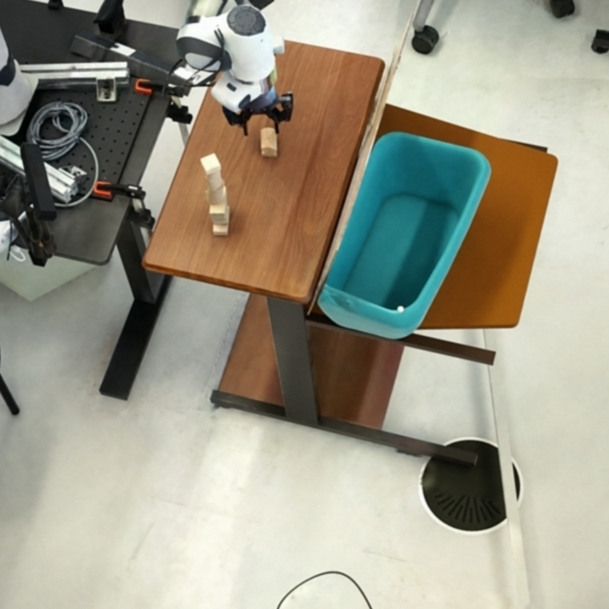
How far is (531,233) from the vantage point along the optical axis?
321.3 centimetres

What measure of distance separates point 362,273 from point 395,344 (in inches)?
23.06

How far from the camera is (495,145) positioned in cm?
332.1

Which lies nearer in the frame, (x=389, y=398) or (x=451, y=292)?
(x=451, y=292)

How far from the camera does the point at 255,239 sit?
3.083 metres

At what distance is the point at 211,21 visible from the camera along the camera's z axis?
2.844 meters

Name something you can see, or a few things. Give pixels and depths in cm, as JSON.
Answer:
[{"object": "coiled grey cable", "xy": [38, 117], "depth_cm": 328.0}, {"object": "teal tub", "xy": [378, 294], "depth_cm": 316.4}, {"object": "cardboard sheet", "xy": [350, 195], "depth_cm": 313.2}]

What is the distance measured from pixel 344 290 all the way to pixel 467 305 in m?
0.251

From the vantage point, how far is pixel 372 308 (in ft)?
9.781

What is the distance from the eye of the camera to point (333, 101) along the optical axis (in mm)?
3230

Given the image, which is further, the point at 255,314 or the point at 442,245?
the point at 255,314

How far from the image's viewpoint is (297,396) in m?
3.530

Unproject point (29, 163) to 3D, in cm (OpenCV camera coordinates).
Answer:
(-51.4, -26.4, 290.1)

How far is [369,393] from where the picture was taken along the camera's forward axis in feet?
12.086

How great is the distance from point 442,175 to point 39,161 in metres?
0.828

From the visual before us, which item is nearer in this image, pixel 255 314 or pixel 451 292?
pixel 451 292

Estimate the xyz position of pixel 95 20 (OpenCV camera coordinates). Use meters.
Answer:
(-0.452, -0.616, 3.359)

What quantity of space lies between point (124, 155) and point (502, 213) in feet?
2.621
